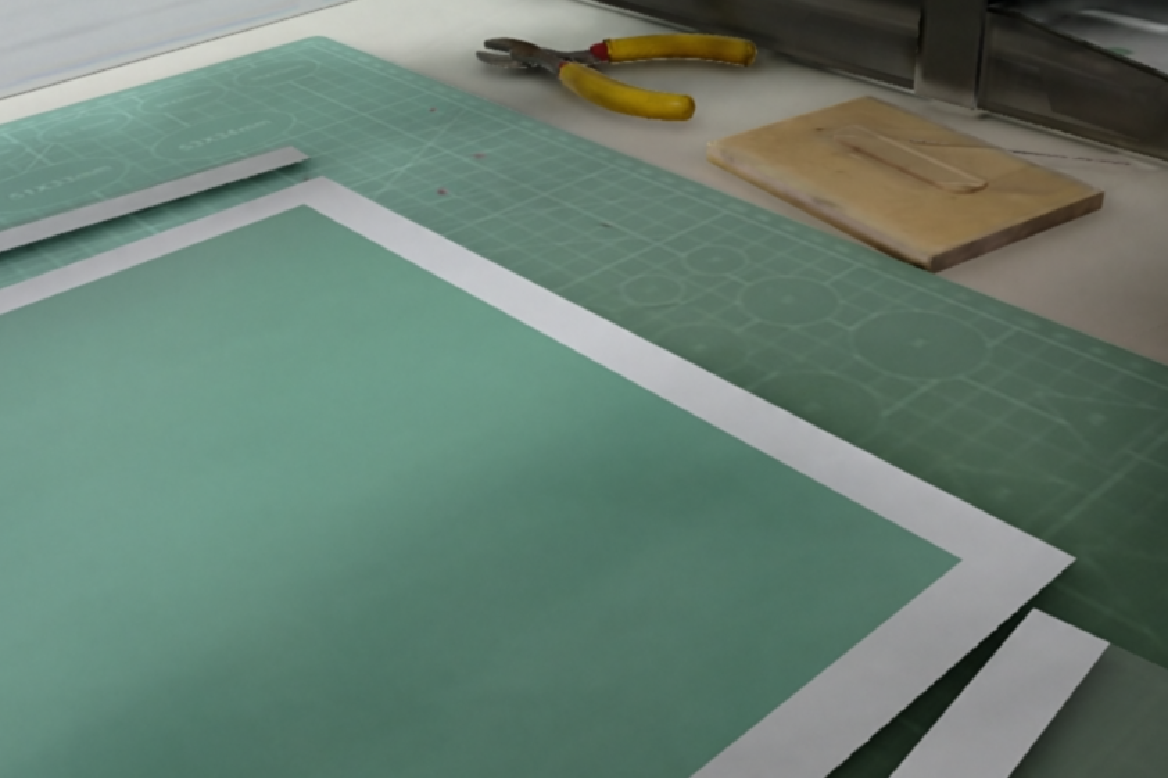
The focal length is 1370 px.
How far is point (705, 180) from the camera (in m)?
0.440
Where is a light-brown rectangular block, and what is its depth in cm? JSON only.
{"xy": [827, 154], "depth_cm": 43.9}
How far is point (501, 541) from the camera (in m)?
0.278
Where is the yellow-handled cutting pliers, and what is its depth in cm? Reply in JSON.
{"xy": [563, 68], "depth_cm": 51.1}
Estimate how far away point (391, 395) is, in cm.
32.7
